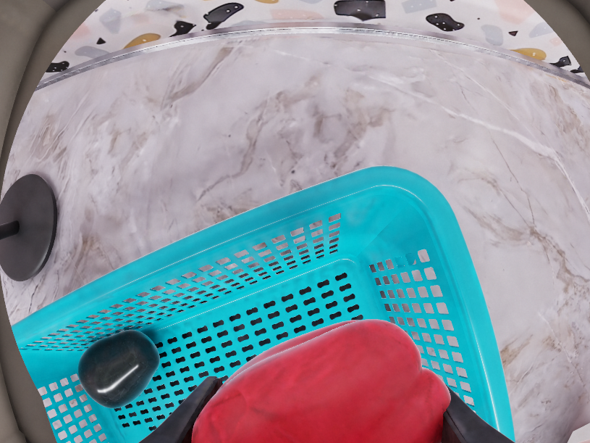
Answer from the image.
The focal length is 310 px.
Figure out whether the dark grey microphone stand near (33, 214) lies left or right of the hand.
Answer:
left
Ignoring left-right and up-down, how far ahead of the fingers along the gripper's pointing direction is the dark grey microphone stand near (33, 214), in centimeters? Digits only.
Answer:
16.1
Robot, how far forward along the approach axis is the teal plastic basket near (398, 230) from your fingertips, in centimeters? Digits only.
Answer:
9.6
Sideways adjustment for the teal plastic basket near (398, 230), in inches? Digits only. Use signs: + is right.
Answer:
1.8
